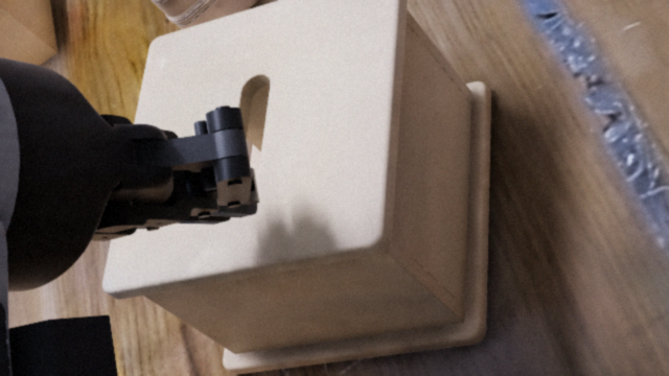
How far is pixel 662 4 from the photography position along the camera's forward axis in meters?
0.60

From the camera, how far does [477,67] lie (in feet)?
2.12

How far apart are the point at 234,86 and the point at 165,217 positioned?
16.3cm

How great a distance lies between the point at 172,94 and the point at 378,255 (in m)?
0.15

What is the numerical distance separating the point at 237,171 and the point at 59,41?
514 mm

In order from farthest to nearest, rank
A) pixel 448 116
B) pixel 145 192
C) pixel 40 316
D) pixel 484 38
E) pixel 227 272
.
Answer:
pixel 40 316 > pixel 484 38 > pixel 448 116 > pixel 227 272 > pixel 145 192

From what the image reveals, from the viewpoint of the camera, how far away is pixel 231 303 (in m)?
0.56

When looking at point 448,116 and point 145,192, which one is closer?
point 145,192

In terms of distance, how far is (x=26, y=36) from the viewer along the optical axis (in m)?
0.83

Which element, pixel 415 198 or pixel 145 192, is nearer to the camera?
pixel 145 192

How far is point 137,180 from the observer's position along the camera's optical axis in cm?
37.9

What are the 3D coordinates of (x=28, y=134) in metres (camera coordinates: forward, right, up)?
(0.338, -0.088, 0.016)

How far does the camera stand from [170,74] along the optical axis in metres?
0.60

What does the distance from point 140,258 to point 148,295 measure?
2.6 centimetres

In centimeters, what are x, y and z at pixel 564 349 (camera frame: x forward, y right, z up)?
(54.0, 10.6, -7.5)

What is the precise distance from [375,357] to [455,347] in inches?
1.73

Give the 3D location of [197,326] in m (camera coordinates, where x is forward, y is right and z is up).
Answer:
(0.594, -0.070, -0.070)

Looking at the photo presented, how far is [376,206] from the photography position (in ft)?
1.61

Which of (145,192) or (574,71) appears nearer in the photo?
(145,192)

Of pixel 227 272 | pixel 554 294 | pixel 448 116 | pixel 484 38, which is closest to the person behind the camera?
pixel 227 272

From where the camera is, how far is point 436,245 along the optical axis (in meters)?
0.55

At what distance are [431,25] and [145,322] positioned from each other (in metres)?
0.24

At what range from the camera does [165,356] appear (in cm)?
66.2
